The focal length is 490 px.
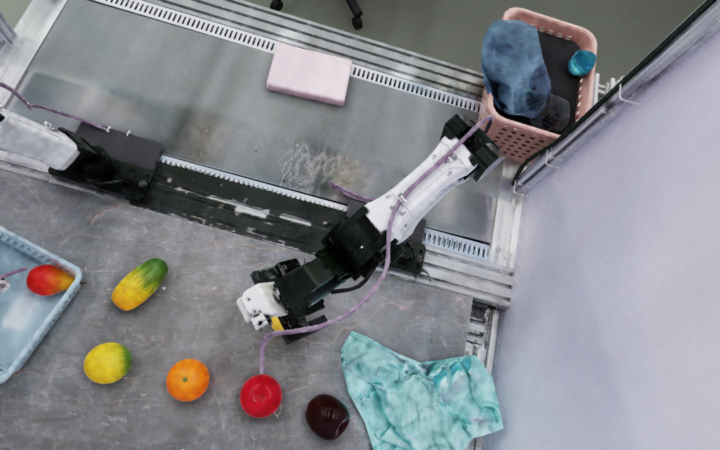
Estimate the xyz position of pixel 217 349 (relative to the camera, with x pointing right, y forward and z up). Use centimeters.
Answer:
(-28.4, 98.3, -24.8)

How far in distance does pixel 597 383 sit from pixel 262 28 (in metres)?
1.078

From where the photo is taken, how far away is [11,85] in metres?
1.096

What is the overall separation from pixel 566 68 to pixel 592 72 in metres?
0.058

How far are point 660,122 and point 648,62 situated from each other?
10.0 cm

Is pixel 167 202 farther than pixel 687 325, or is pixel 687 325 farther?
pixel 167 202

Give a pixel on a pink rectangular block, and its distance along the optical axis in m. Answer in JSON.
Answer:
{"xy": [327, 80], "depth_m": 1.189}

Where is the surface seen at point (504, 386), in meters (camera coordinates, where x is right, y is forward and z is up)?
(0.300, 1.018, -0.334)

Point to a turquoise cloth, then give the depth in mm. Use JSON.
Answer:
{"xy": [400, 385], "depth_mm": 966}

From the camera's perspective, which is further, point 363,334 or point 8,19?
point 8,19

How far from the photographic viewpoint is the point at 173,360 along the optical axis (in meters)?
0.963

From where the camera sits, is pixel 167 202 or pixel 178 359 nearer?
pixel 178 359

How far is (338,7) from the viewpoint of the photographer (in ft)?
7.434

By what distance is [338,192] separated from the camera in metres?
1.127

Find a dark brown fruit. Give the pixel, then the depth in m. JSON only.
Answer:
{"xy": [336, 413], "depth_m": 0.903}

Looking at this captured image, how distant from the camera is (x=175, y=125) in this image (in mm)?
1123

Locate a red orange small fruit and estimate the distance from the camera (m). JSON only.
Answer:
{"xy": [41, 282], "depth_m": 0.918}

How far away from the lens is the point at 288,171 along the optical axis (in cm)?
112.7

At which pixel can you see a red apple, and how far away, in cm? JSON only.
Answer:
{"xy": [266, 396], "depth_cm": 90.6}

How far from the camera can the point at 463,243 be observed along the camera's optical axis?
44.69 inches

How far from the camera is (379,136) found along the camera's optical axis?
1193mm

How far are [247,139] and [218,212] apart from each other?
0.621ft
